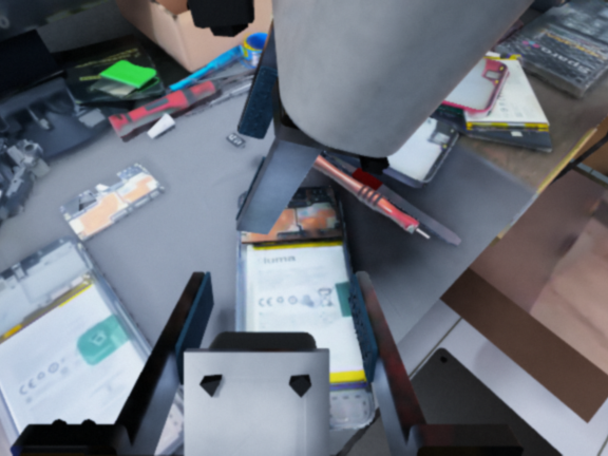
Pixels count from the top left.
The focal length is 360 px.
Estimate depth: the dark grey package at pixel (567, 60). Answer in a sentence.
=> It's roughly 34.3 cm from the lens.
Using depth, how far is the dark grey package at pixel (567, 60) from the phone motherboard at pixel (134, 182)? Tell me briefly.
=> Straight line: 40.2 cm.
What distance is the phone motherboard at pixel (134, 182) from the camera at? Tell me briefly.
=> Roughly 26.4 cm from the viewpoint.
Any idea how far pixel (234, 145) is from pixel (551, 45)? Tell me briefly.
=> 32.5 cm or so.
